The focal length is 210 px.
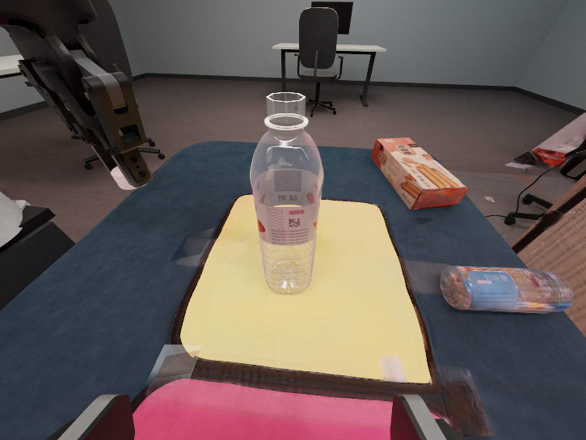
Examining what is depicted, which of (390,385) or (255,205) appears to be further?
(390,385)

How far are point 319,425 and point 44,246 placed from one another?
1.686 ft

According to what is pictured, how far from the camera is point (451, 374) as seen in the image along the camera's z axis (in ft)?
0.707

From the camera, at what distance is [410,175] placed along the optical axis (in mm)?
409

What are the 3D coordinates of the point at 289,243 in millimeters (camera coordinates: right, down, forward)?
(-3, 22, 198)

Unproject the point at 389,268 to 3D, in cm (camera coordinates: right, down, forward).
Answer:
(14.1, 7.1, 30.5)

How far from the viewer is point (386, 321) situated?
0.251m

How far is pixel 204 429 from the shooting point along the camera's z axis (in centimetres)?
18.4

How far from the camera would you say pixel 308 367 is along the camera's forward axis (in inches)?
8.55

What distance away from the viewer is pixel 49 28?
0.436ft

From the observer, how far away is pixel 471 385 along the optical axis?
8.22 inches

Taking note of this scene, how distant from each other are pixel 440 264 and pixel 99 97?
16.52 inches

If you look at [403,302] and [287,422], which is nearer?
[287,422]

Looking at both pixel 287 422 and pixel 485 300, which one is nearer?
pixel 287 422

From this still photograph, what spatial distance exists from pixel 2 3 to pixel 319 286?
0.334 m

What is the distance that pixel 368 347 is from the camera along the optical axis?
0.231 meters

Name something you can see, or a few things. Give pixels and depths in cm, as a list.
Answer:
- yellow cloth (362, 325): 24.7 cm
- clear plastic bottle (510, 297): 23.1 cm
- orange biscuit box (423, 171): 41.8 cm
- clear water bottle (279, 172): 15.1 cm

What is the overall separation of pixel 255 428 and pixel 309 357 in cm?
7.4
